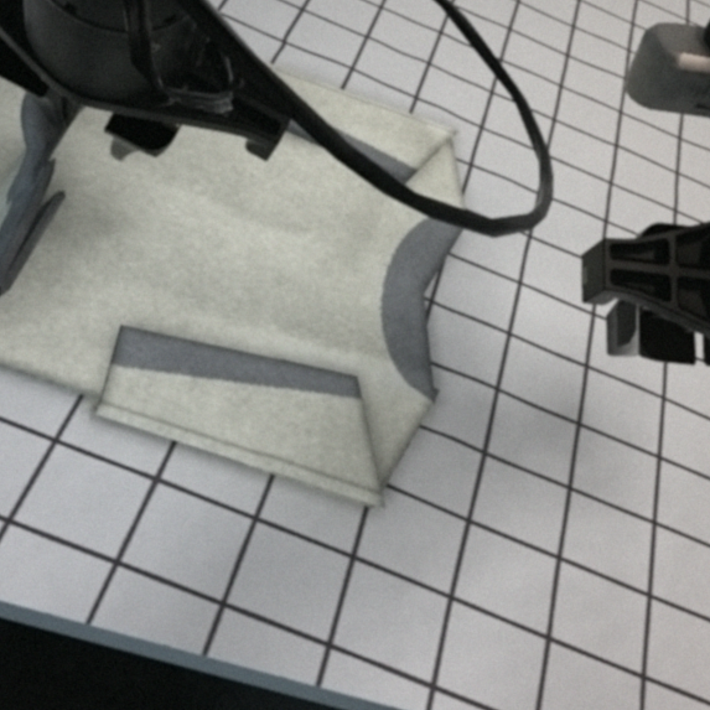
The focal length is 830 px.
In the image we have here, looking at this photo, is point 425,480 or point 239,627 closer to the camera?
point 239,627

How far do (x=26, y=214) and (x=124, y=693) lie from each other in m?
0.832

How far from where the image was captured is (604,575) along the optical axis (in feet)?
1.367

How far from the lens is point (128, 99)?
0.947 feet

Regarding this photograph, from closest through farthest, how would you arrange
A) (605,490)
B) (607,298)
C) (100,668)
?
(607,298)
(605,490)
(100,668)

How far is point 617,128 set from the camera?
605mm

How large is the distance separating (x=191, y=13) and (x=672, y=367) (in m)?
0.429

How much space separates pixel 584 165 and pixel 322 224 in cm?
21.1

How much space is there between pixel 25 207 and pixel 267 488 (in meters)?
0.163

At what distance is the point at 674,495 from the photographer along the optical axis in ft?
1.487

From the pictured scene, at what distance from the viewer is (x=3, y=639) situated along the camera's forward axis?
1003 mm

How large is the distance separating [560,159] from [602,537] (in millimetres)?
268

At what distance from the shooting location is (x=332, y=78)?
546mm

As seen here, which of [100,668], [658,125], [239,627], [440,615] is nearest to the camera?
[239,627]

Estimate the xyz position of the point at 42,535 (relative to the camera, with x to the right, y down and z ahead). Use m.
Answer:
(-0.131, 0.076, 0.350)

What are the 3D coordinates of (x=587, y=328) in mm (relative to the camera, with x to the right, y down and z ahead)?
(138, -16, 497)

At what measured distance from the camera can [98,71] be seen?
0.880 ft

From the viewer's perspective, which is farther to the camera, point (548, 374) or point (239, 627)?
point (548, 374)

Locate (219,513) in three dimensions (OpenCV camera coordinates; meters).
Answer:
(-0.061, 0.071, 0.376)

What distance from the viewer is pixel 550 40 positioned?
0.639 metres

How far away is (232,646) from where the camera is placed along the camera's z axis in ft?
1.148

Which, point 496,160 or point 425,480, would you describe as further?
point 496,160

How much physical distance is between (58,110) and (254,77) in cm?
23.1
